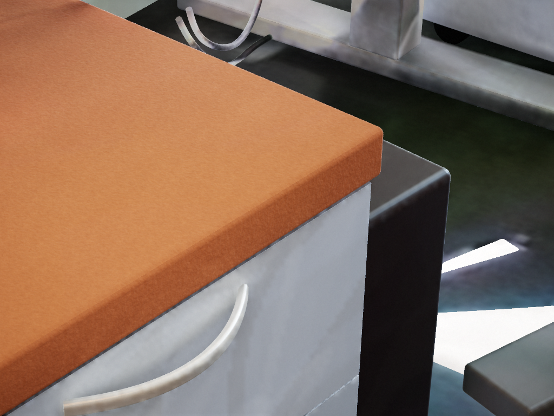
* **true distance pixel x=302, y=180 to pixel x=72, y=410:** 20.0 centimeters
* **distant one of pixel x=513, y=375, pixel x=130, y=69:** pixel x=513, y=375
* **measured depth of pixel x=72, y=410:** 84.6 centimeters
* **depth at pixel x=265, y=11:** 231.7 centimeters
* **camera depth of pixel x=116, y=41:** 108.6 centimeters
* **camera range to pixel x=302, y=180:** 94.5 centimeters
